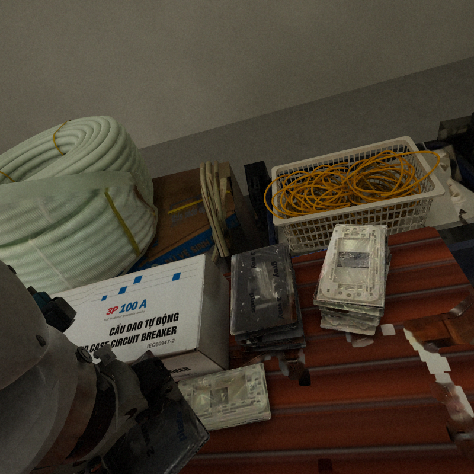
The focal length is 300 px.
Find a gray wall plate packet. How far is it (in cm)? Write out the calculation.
Pixel: (256, 290)
Opposite edges: (231, 291), (293, 284)
Span in the image = √((293 - 231)² + (291 - 284)²) = 62 px
Actual span ≈ 8.6 cm
Depth = focal length · actual span / span in the image = 300 · 8.6 / 62 = 41.6 cm
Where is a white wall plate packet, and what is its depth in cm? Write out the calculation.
Pixel: (346, 269)
Opposite edges: (323, 264), (386, 266)
Span in the image = √((386 - 323)² + (266 - 264)²) = 63 px
Actual span ≈ 7.6 cm
Depth = focal length · actual span / span in the image = 300 · 7.6 / 63 = 36.2 cm
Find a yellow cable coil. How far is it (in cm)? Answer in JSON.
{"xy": [335, 202], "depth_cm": 77.4}
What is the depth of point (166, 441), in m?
0.274
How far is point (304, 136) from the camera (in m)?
1.798
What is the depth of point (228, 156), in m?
1.917
